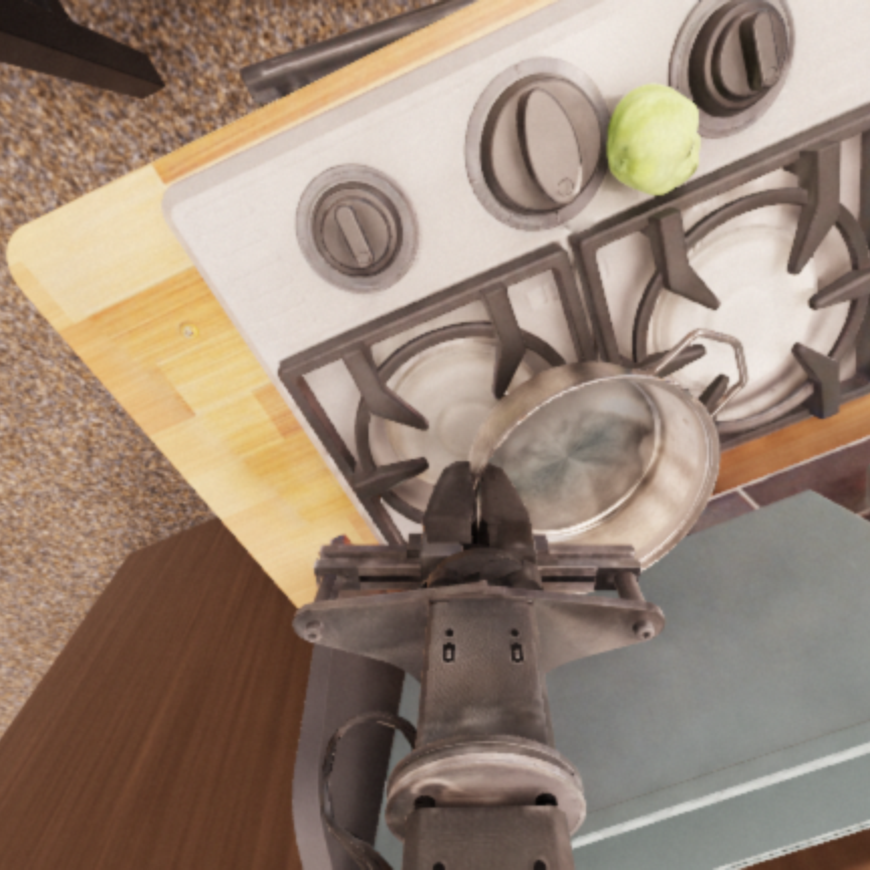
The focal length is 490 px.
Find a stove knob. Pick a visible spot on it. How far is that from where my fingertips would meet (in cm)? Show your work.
Where the fingertips would meet: pixel (476, 489), depth ≈ 18.9 cm
Stove knob: pixel (365, 234), depth ≈ 18.5 cm
Forward = object depth - fingertip depth = 18.5 - 18.9 = -0.4 cm
Right of the fingertips ≈ -4.2 cm
Down from the fingertips ≈ -9.6 cm
Straight-line distance = √(forward² + right² + down²) = √((-0.4)² + (-4.2)² + (-9.6)²) = 10.5 cm
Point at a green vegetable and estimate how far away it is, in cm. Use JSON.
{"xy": [651, 121], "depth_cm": 16.7}
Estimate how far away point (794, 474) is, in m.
0.299
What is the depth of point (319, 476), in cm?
26.8
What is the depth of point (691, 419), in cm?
18.1
